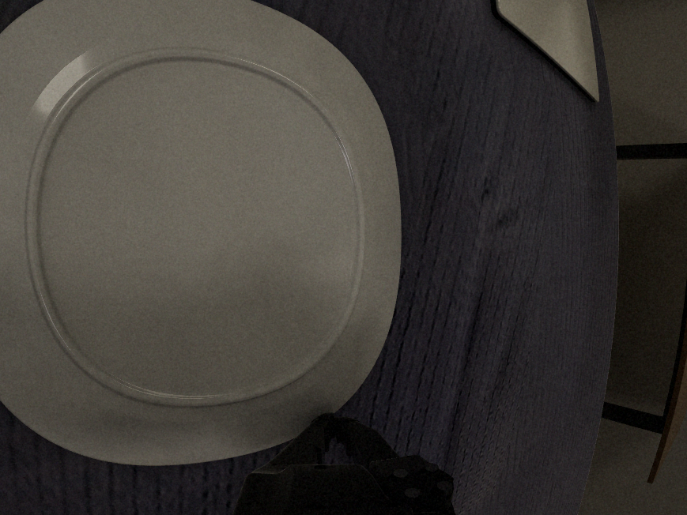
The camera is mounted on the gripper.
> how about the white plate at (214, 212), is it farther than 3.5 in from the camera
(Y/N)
Y
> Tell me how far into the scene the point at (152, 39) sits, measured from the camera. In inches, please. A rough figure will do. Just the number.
5
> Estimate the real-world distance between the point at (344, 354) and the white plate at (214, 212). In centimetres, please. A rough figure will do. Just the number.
8
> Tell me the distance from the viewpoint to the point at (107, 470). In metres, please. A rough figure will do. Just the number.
0.13
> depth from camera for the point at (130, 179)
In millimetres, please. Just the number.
118
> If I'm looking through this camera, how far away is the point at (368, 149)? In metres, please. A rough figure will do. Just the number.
0.18
